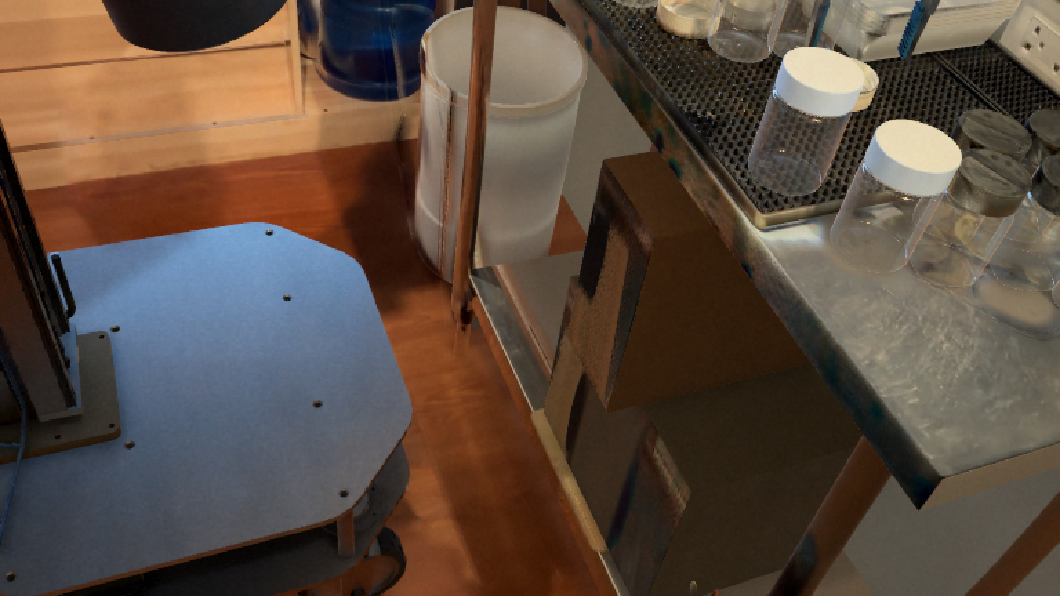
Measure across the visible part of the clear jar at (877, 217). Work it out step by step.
Actual span ≈ 6.0 cm
Edges: (843, 202), (920, 237)
Apparent span = √((920 − 843)² + (237 − 202)²) = 85 px
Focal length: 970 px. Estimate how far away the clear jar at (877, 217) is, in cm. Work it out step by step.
Distance = focal length × actual span ÷ apparent span = 970 × 6.0 ÷ 85 = 68.5 cm
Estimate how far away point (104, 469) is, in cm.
115.3
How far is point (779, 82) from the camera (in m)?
0.72
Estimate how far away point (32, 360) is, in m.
1.07
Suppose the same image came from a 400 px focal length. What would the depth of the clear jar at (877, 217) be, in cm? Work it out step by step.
Distance = focal length × actual span ÷ apparent span = 400 × 6.0 ÷ 85 = 28.2 cm
